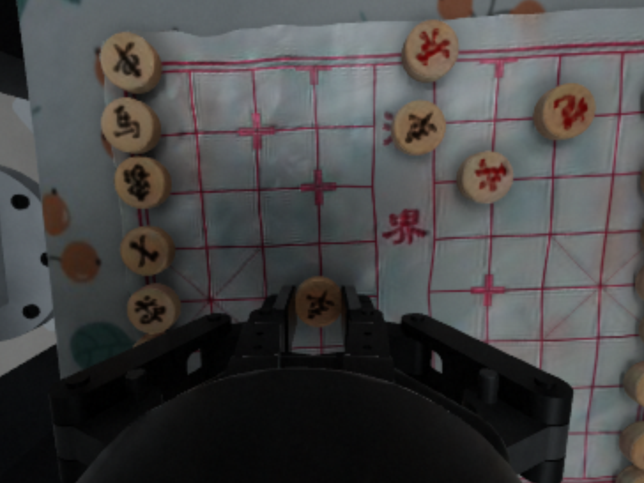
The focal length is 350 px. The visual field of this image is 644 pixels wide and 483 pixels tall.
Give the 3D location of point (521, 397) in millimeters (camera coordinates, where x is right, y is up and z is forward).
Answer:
(50, -39, 88)

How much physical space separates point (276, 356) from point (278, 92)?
13.1cm

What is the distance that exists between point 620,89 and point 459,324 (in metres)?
0.139

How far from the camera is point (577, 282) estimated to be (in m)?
0.184

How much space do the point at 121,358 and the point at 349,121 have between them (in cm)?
13.6

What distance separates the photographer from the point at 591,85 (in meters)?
0.169

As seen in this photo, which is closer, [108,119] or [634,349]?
[108,119]

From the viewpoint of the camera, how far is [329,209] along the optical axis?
17.9 cm

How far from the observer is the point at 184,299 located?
19.0 centimetres

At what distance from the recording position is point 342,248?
0.183 meters

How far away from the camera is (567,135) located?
16.3 centimetres

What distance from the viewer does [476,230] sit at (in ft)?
0.593

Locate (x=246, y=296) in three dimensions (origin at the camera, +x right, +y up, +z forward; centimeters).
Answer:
(-4.1, -2.9, 18.8)

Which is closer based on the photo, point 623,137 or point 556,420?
point 556,420

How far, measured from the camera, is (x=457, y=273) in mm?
185

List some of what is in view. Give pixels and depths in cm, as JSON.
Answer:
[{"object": "wooden chess piece red cannon", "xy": [563, 117], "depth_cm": 16.1}, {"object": "wooden chess piece red soldier", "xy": [427, 50], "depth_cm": 15.7}, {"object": "wooden chess piece black soldier", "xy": [312, 292], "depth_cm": 17.4}]

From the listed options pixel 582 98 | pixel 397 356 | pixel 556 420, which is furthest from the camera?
pixel 582 98

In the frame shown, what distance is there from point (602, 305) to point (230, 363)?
19.9 centimetres
